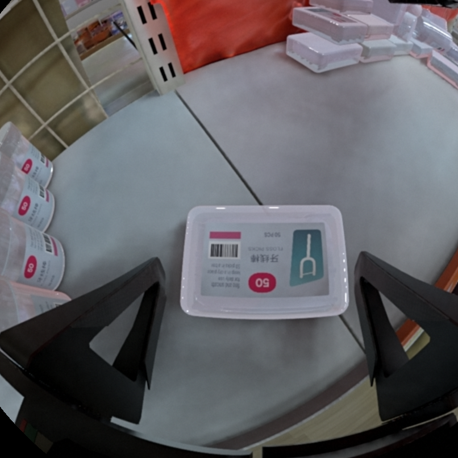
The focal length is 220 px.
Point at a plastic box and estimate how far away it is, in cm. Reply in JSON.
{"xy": [274, 281], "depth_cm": 9.6}
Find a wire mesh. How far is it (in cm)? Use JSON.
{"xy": [36, 133], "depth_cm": 14.1}
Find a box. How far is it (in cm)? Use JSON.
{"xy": [341, 30], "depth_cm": 16.1}
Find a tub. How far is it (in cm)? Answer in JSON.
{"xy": [3, 187], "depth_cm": 8.6}
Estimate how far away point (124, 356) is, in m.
0.070
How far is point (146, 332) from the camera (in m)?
0.079
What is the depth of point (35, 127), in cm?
14.6
